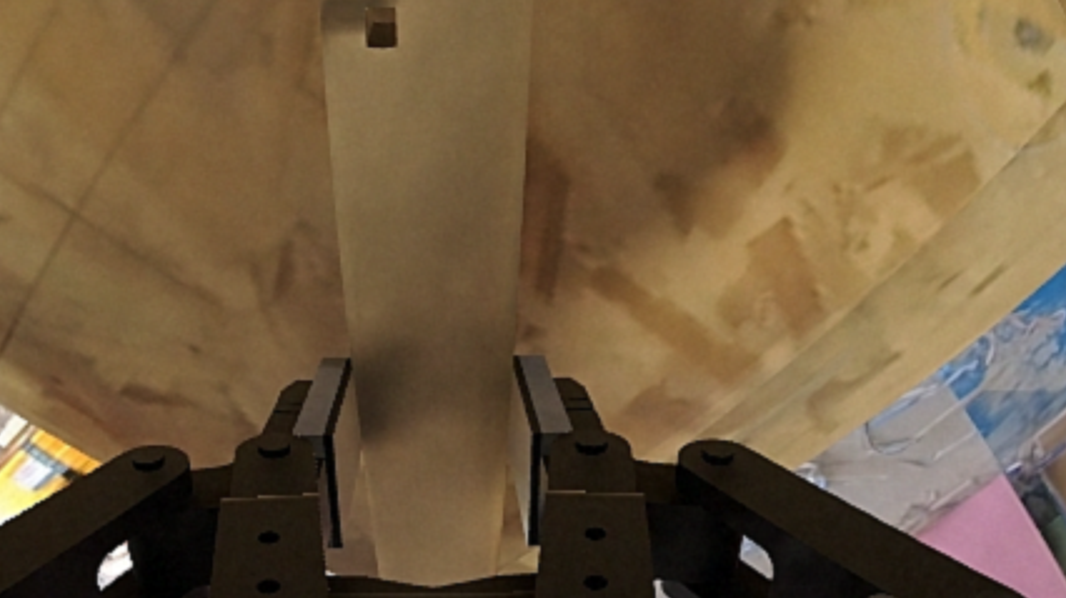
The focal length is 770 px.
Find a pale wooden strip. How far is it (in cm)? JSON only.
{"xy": [454, 163], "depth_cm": 12.1}
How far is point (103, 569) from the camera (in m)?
1.565
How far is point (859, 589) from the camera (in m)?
0.072
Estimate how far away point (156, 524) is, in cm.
9.7
